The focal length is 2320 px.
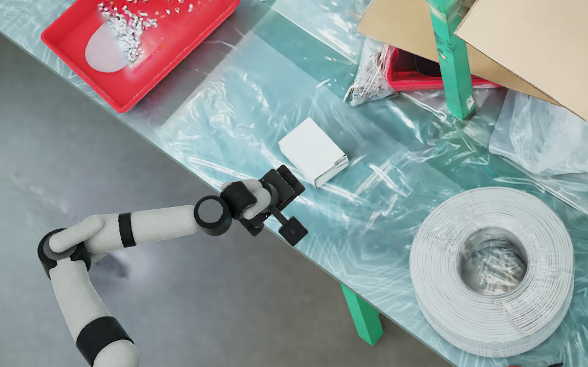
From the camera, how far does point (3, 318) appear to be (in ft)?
17.82

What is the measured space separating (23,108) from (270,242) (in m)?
0.70

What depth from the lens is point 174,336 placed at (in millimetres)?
5371

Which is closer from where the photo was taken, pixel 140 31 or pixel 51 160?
pixel 140 31

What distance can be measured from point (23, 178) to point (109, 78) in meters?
0.82

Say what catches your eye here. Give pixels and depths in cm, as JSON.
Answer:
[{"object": "red tray", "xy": [167, 32], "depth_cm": 479.5}, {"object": "small white card box", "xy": [313, 166], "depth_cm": 461.4}, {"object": "large light-grey coil", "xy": [511, 324], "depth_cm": 439.9}]

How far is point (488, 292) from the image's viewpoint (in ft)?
14.94

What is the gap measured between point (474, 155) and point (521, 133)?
10.3 centimetres

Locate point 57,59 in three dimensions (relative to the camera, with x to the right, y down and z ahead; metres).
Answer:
(-0.490, -0.256, 4.809)

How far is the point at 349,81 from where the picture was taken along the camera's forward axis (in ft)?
15.49

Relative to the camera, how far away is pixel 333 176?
4.66 m

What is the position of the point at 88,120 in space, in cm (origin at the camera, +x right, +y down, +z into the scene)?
(-49.1, -15.0, 555.6)

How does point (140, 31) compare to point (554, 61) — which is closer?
point (554, 61)

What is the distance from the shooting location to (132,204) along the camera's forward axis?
548.0cm

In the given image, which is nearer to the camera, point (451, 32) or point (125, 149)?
point (451, 32)

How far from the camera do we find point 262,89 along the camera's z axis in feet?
15.54

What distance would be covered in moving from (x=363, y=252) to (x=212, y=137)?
0.40 m

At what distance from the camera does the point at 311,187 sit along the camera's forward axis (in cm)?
466.3
